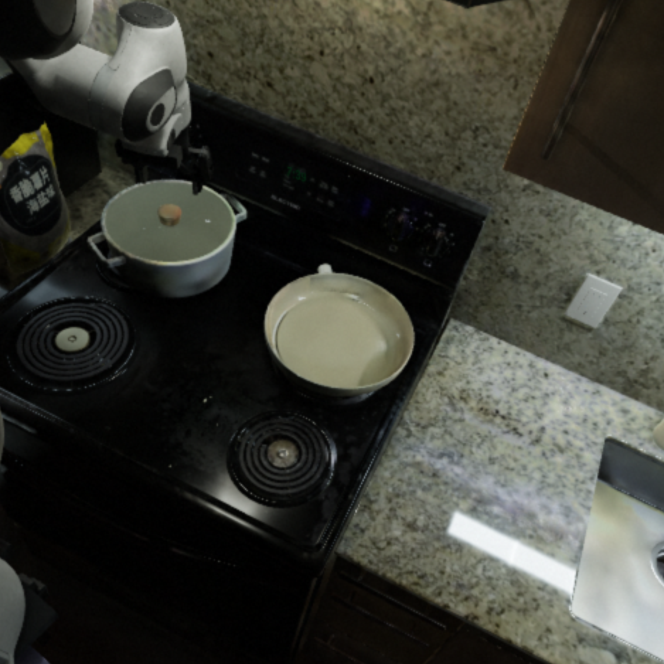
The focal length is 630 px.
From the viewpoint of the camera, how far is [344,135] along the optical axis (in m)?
1.231

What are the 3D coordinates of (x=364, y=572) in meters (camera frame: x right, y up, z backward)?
(0.058, -0.419, -1.106)

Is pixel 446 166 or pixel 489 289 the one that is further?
pixel 489 289

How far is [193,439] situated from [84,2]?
26.96 inches

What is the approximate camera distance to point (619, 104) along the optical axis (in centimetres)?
67.7

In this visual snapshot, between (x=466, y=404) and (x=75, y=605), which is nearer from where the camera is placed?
(x=466, y=404)

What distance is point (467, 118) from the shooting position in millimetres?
1089

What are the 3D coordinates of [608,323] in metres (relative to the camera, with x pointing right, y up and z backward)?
(0.562, 0.017, -1.241)

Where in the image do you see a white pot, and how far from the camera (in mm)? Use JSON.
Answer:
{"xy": [156, 278], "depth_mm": 1193}

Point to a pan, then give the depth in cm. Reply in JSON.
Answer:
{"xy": [358, 315], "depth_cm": 128.8}

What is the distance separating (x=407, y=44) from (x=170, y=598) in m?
1.231

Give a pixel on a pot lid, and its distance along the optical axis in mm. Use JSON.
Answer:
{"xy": [157, 211], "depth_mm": 1215}

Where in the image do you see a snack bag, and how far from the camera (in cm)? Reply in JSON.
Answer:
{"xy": [21, 181], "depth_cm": 120.7}

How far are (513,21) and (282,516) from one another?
85.6 centimetres

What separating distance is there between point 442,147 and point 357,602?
0.885m

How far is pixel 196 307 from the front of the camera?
126.6 centimetres

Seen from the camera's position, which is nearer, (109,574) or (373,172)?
(373,172)

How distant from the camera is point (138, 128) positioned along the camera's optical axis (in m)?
0.827

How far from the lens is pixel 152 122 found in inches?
33.09

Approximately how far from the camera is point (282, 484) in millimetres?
1036

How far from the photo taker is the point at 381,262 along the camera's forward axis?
1.294 m
